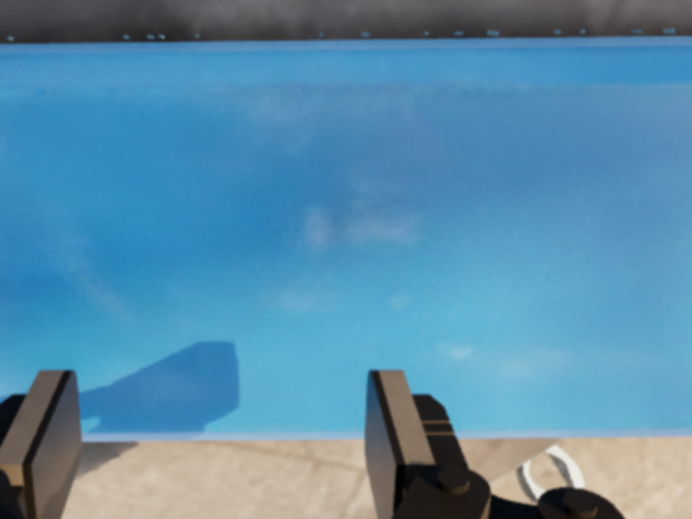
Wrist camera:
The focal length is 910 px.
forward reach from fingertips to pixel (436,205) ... 5.3 centimeters
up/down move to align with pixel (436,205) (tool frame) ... up 2.9 centimeters
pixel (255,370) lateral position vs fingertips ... right 0.7 centimeters
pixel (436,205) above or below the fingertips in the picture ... above
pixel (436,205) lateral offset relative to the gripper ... right 5.2 centimeters
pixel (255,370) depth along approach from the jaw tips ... 5.2 centimeters
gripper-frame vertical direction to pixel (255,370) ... down
